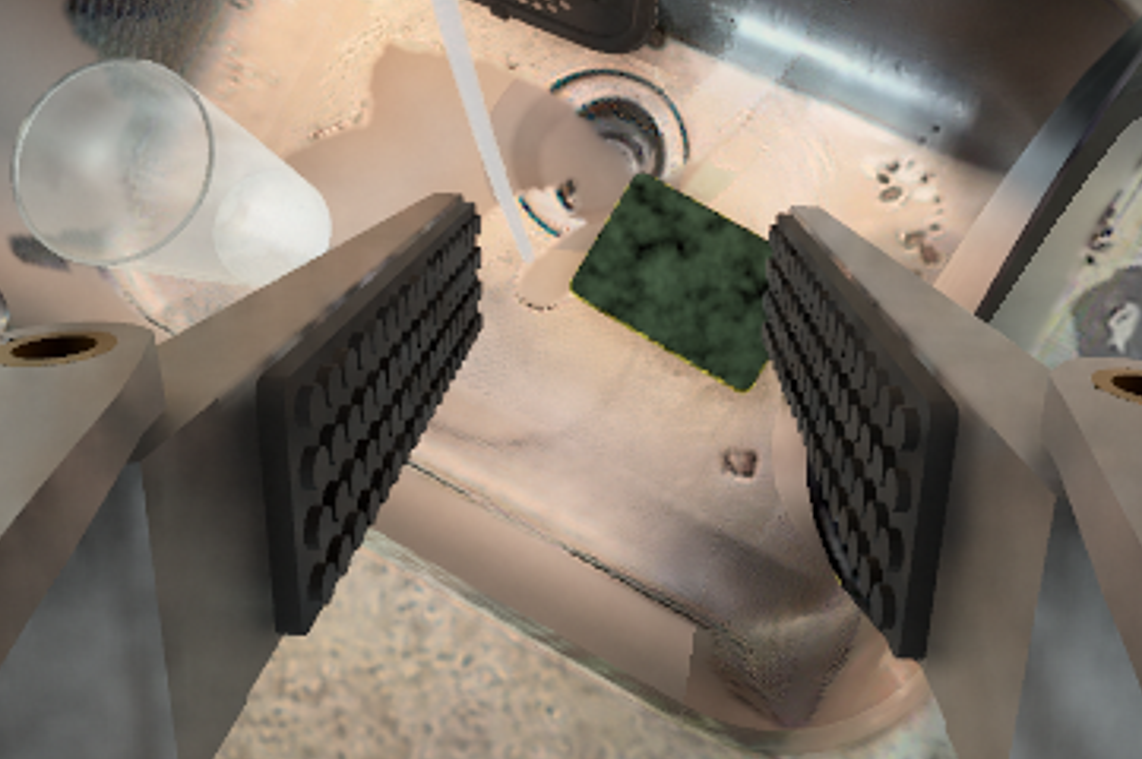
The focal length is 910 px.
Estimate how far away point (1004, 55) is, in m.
0.39
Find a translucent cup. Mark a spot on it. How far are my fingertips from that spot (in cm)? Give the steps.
Where the fingertips would meet: at (623, 274), depth ≈ 13.3 cm
Translucent cup: at (118, 203), depth ≈ 41.4 cm
Forward = object depth − fingertip depth = 41.4 − 13.3 = 28.1 cm
Right of the fingertips ≈ -23.3 cm
Down from the fingertips ≈ -4.1 cm
Straight-line distance = √(forward² + right² + down²) = √(28.1² + (-23.3)² + (-4.1)²) = 36.7 cm
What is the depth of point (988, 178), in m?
0.45
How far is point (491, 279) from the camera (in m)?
0.47
